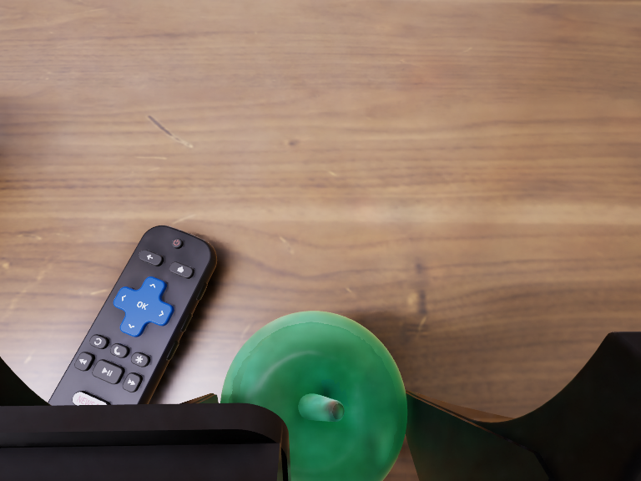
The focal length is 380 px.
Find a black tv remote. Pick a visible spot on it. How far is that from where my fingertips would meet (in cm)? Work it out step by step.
Where the fingertips would meet: at (310, 401), depth ≈ 15.3 cm
Black tv remote: at (143, 332), depth ≈ 18.3 cm
Ahead = object depth - fingertip depth = 18.3 - 15.3 = 3.0 cm
Right of the fingertips ≈ -8.1 cm
Down from the fingertips ≈ -2.0 cm
Distance = √(ahead² + right² + down²) = √(3.0² + (-8.1)² + (-2.0)²) = 8.9 cm
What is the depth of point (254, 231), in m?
0.220
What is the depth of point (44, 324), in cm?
20.2
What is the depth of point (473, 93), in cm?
25.4
